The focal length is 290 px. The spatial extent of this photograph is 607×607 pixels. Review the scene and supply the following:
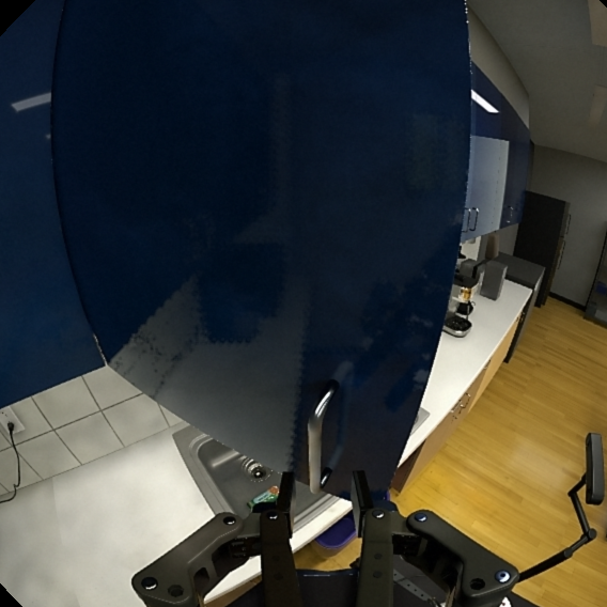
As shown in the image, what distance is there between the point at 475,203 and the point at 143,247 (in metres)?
1.342

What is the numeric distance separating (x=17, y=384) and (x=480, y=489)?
2191 millimetres

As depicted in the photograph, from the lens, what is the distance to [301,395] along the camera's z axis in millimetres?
185

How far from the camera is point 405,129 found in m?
0.094

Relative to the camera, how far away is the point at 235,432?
0.258 meters

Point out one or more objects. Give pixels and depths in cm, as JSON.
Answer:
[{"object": "cupboard door", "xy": [501, 212], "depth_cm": 144.0}]

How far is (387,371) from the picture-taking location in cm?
14.5

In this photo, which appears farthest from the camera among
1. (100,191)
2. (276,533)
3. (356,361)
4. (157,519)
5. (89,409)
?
(89,409)

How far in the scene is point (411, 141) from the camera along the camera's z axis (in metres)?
0.095

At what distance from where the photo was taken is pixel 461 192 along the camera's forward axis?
0.094 metres

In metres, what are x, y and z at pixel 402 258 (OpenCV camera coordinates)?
(0.042, -0.020, 0.117)

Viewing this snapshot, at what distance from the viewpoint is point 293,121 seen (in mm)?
113

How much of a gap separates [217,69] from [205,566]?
0.231 m

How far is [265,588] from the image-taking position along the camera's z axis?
59 millimetres

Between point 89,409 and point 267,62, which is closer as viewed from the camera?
point 267,62

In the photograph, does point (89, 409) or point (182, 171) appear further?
point (89, 409)

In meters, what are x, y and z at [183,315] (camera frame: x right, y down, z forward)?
(-0.095, 0.009, 0.213)

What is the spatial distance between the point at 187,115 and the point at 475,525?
203.5 cm
